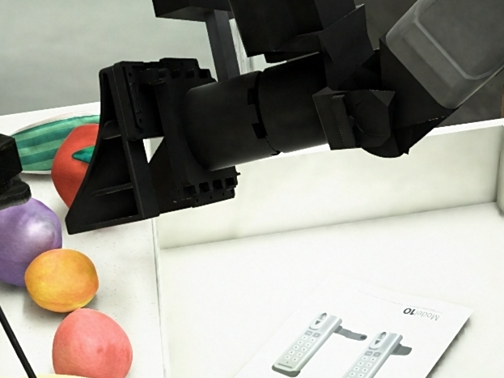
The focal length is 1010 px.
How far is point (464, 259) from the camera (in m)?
1.01
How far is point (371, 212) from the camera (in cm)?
108.1
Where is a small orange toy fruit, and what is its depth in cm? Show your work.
Position in the image: (53, 270)
Opposite edges: (27, 289), (96, 271)
Span in pixels = √((96 − 27)² + (289 − 271)²) = 71 px
Actual span ≈ 5.2 cm
Distance = focal length × actual span / span in pixels = 1010 × 5.2 / 71 = 74.0 cm
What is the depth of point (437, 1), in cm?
52.2
